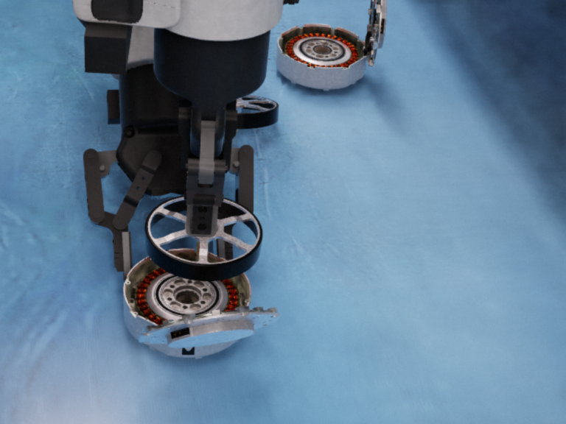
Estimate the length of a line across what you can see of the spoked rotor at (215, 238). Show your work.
Physical size ≈ 8.5 cm
Edges: (144, 234), (261, 242)
Size in pixels = √((261 − 144)² + (242 − 234)²) = 117 px
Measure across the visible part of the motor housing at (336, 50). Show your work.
Physical size ≈ 12.0 cm
Edges: (279, 70), (384, 34)
Size in pixels = √((384 − 279)² + (70 − 34)²) = 111 px
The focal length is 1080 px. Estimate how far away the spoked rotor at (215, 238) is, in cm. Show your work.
Depth = focal length × physical size ÷ size in pixels = 1080 × 8.5 ÷ 117 = 78.5 cm
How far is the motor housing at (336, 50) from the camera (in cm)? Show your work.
Depth = focal length × physical size ÷ size in pixels = 1080 × 12.0 ÷ 111 = 116.8 cm
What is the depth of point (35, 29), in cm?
118.8
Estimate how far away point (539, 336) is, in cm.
86.5
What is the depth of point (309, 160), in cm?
103.3
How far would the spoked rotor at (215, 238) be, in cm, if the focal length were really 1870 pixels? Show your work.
Depth = focal length × physical size ÷ size in pixels = 1870 × 8.5 ÷ 117 = 135.9 cm
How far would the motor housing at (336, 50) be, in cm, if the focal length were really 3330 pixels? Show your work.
Depth = focal length × physical size ÷ size in pixels = 3330 × 12.0 ÷ 111 = 360.0 cm
